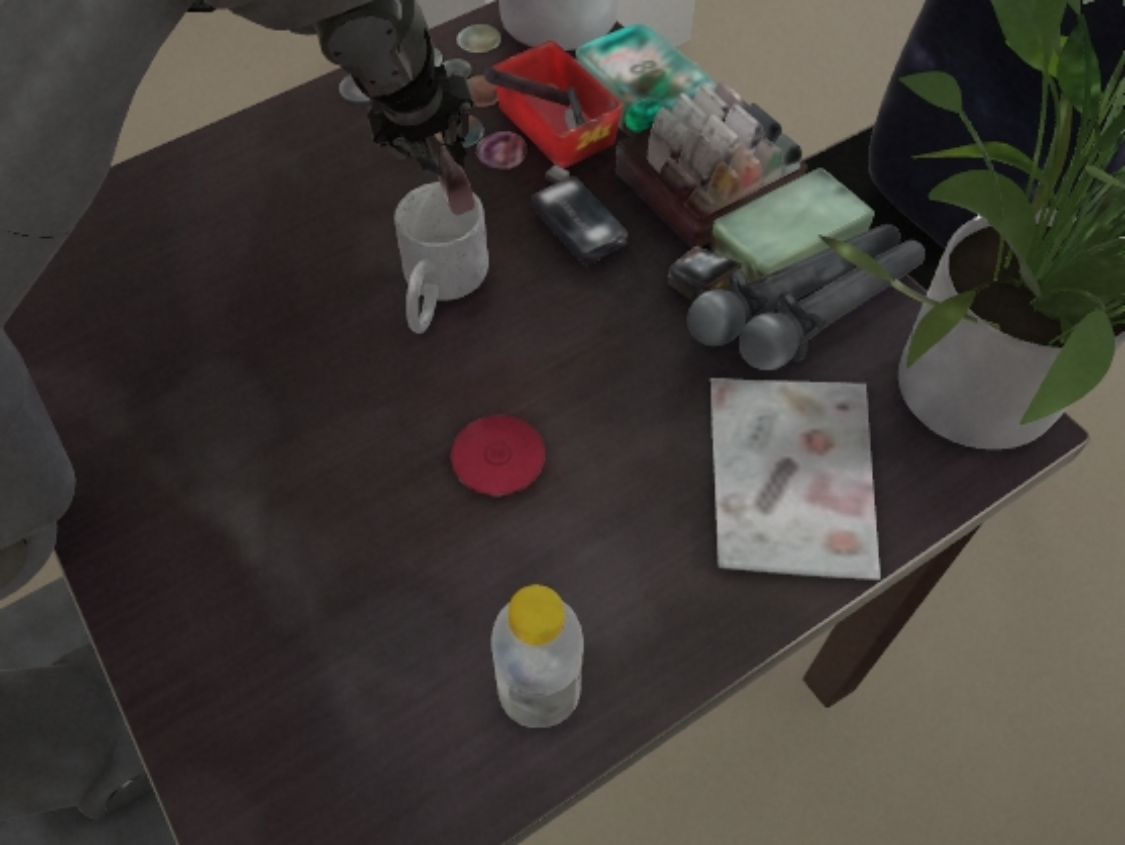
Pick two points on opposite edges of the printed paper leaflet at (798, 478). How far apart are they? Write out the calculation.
Real size ≈ 14.3 cm
Opposite edges: (715, 482), (872, 475)
Size in pixels = √((872 - 715)² + (482 - 475)²) = 157 px
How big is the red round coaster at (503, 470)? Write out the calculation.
Real size ≈ 9.0 cm
Opposite edges: (450, 454), (545, 454)
Size in pixels = 545 - 450 = 95 px
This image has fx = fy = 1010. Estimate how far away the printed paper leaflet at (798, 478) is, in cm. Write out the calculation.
Distance = focal length · real size / size in pixels = 1010 · 14.3 / 157 = 92.0 cm
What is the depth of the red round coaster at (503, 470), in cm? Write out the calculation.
Distance = focal length · real size / size in pixels = 1010 · 9.0 / 95 = 95.7 cm
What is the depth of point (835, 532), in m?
0.892
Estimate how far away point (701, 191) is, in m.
1.050
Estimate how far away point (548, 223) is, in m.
1.103
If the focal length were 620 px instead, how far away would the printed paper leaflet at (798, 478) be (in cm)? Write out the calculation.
Distance = focal length · real size / size in pixels = 620 · 14.3 / 157 = 56.5 cm
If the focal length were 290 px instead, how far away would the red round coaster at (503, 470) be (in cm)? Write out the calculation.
Distance = focal length · real size / size in pixels = 290 · 9.0 / 95 = 27.5 cm
